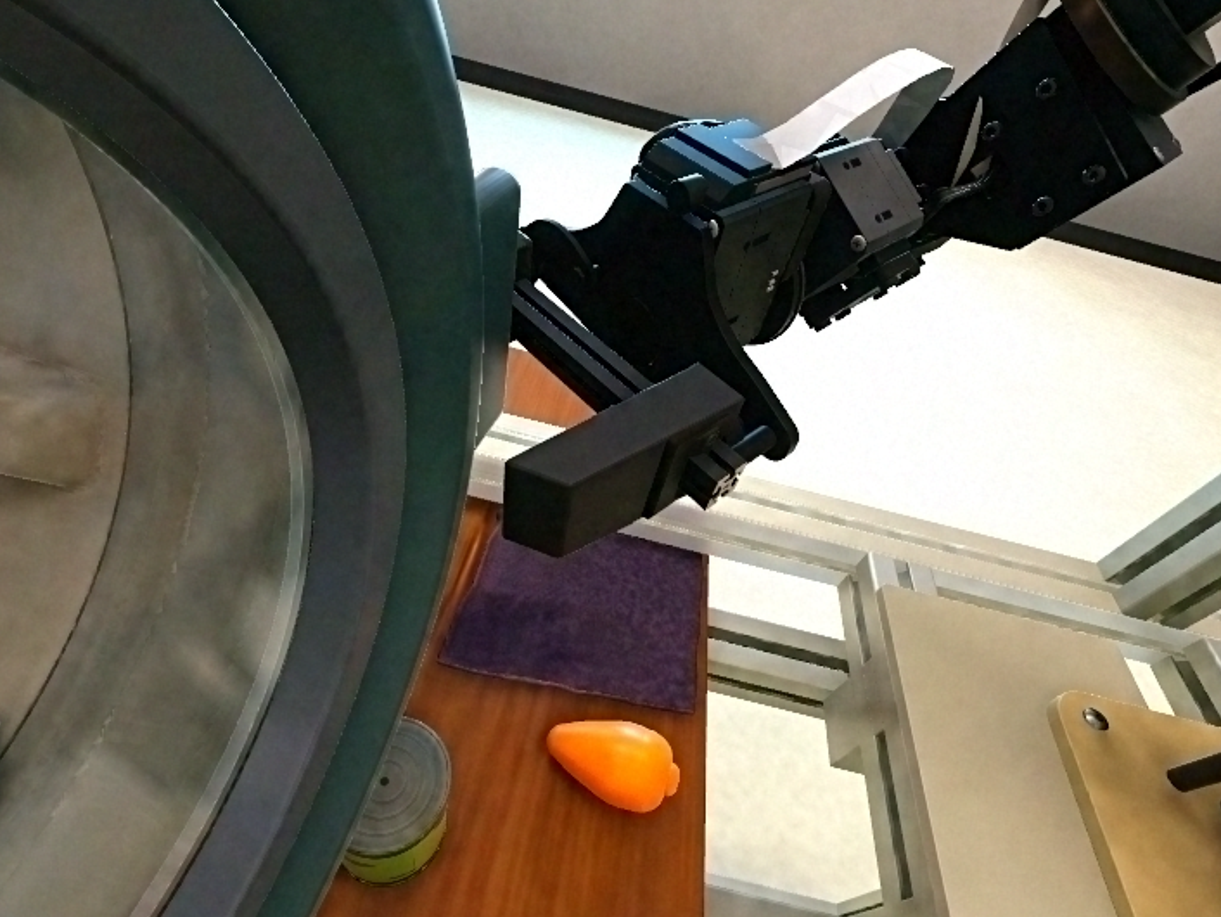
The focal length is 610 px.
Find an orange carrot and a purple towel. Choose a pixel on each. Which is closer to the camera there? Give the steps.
Orange carrot: pixel (621, 775), depth: about 24.7 cm
Purple towel: pixel (590, 602), depth: about 32.5 cm
Comparison: 24.7 < 32.5
Closer to the camera: orange carrot
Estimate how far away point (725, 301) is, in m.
0.149
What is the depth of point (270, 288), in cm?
8.1
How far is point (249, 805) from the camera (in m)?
0.121
